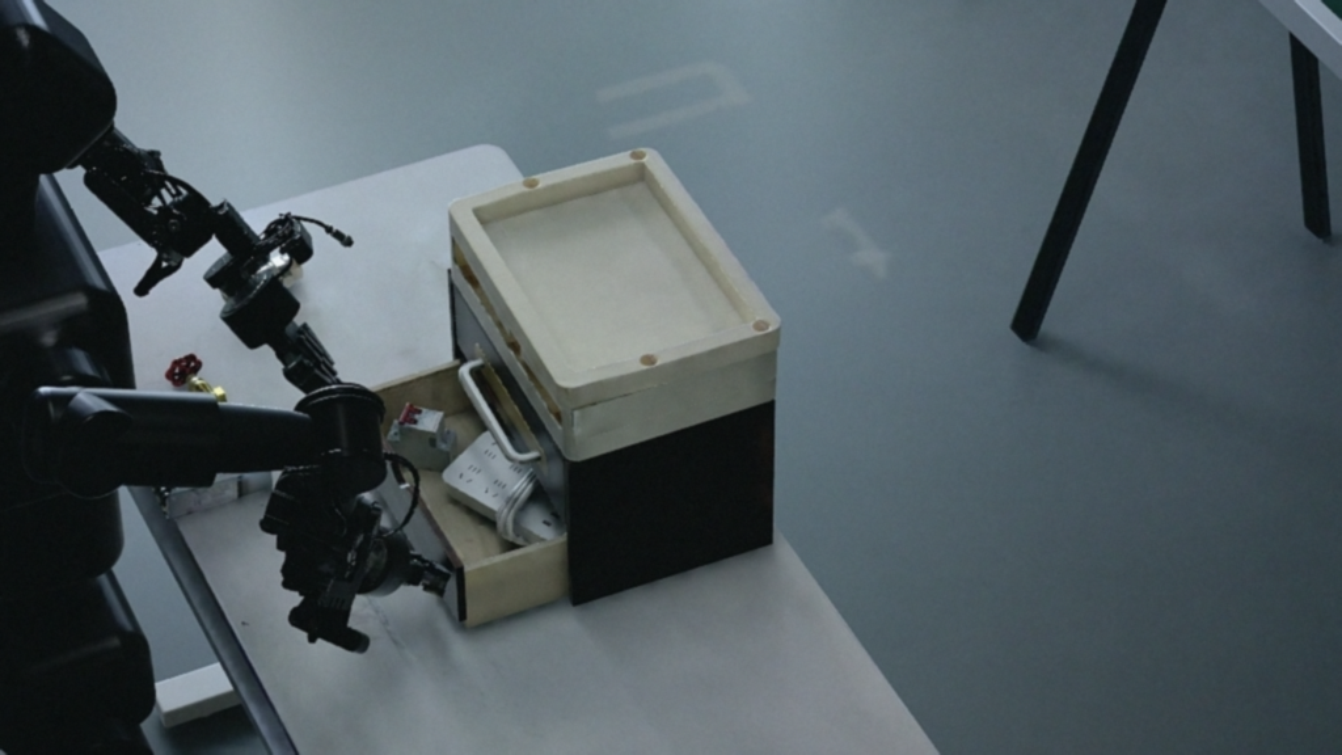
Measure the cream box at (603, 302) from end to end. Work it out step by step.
Real size ~ 28.1 cm
Opposite edges: (490, 338), (737, 260)
Size in pixels = sqrt((737 - 490)**2 + (338 - 260)**2) = 259 px
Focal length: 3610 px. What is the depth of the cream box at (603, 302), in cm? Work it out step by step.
Depth = focal length * real size / size in pixels = 3610 * 28.1 / 259 = 391.7 cm
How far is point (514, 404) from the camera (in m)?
3.92
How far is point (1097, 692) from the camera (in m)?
4.85
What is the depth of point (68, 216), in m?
3.51
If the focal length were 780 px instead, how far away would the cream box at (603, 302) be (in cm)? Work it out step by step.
Depth = focal length * real size / size in pixels = 780 * 28.1 / 259 = 84.6 cm
